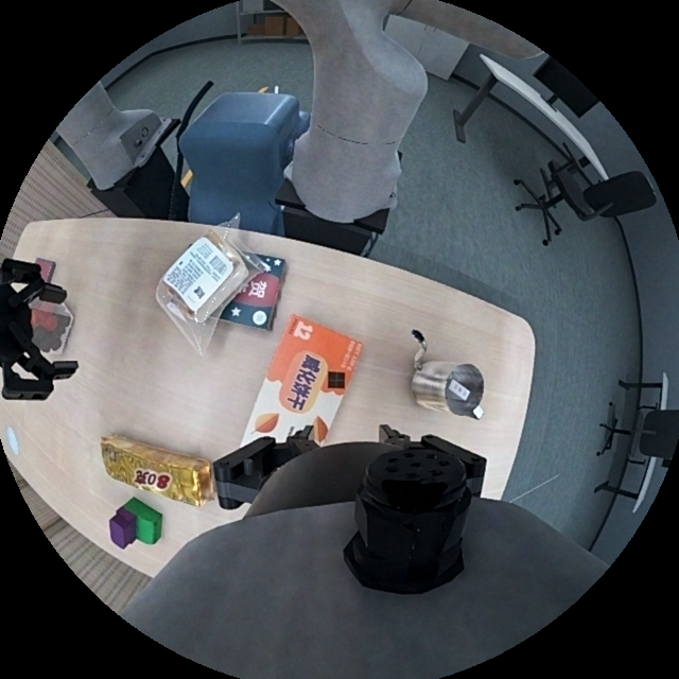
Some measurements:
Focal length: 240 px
Q1. depth check: the silver metal pitcher @ (424, 386) vs the bread @ (224, 255), which is farther
A1. The silver metal pitcher.

Q2. Camera-to-spot at (463, 410) range? Report lengths in centimetres.
A2. Roughly 27.2 cm.

Q3. Find out if the gold snack packet @ (172, 484) is farther than 10 cm from the camera
Yes or no?
A3. yes

